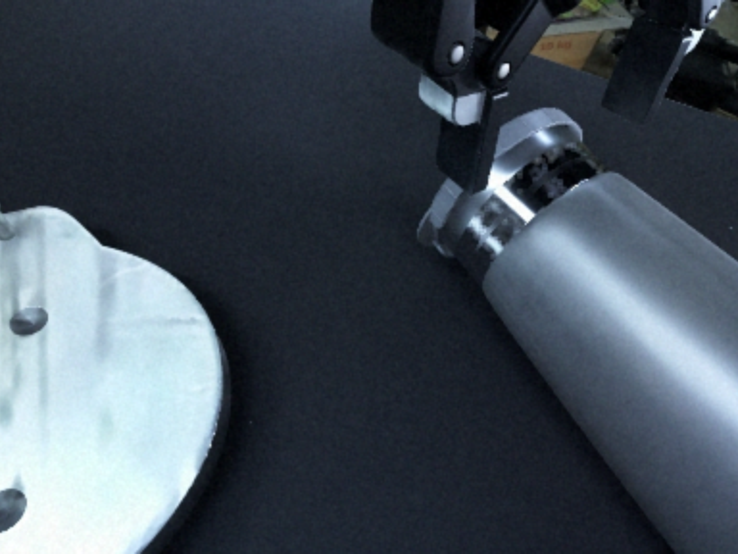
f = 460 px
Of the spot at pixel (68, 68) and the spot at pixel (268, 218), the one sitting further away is the spot at pixel (68, 68).
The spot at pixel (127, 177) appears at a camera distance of 262mm.
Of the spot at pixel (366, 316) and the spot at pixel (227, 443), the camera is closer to the spot at pixel (227, 443).
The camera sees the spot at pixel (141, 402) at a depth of 181mm.
